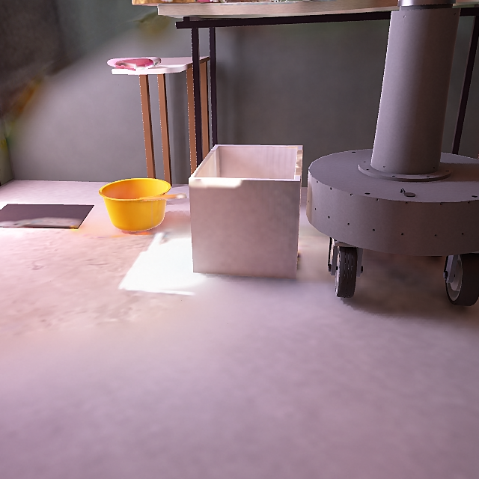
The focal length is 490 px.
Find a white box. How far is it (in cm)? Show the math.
Location: (243, 239)
Endpoints: (190, 207), (299, 212)
Apparent size = √((299 − 190)² + (212 − 207)²) = 109 px
True size ≈ 33.1 cm
Distance from the camera = focal length × true size / apparent size = 490 × 33.1 / 109 = 148.8 cm
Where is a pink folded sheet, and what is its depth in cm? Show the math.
Location: (124, 65)
Endpoints: (110, 65), (160, 63)
Apparent size = √((160 − 110)² + (65 − 63)²) = 50 px
True size ≈ 17.7 cm
Distance from the camera = focal length × true size / apparent size = 490 × 17.7 / 50 = 173.5 cm
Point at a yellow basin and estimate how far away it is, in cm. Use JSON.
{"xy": [147, 205], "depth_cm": 186.4}
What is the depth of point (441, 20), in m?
1.18
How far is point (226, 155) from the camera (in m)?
1.86
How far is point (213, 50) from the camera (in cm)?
212.7
